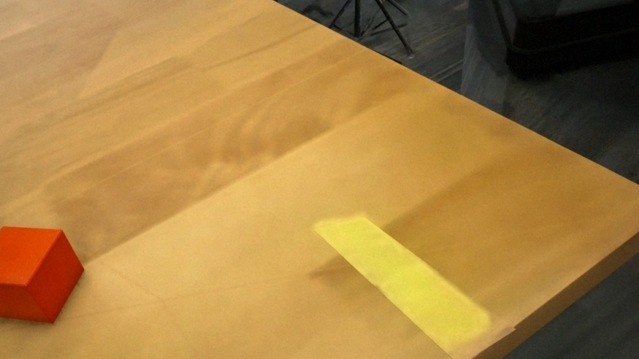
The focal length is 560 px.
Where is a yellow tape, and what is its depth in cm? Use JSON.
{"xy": [458, 311], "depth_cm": 21.9}
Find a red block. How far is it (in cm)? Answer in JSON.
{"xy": [36, 282], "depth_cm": 23.3}
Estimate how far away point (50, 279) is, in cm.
24.2
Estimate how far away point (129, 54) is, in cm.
42.1
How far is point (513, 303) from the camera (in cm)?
21.8
